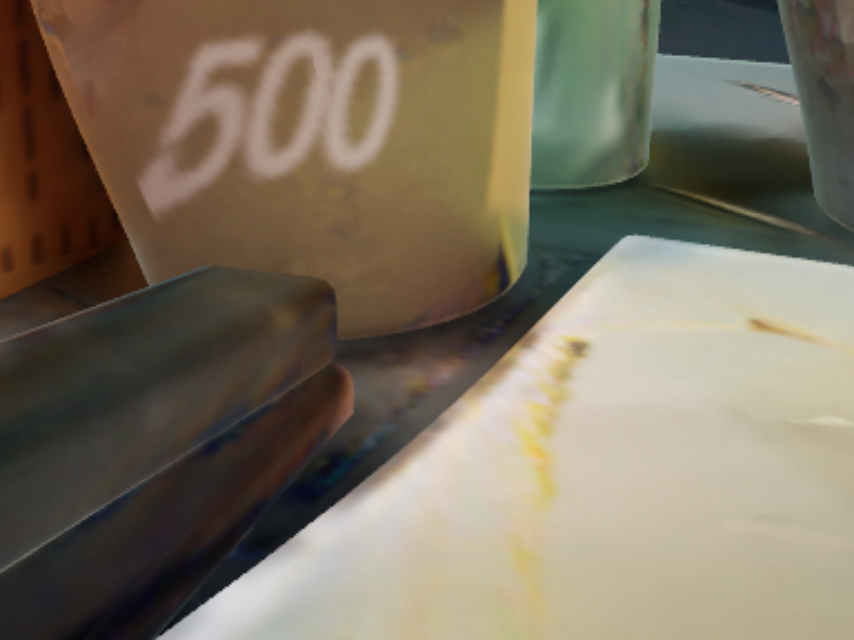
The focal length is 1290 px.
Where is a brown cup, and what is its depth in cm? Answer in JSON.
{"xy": [348, 3], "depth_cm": 26.4}
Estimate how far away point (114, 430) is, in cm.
17.1
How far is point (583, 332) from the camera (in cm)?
25.9
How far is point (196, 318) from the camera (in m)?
0.21
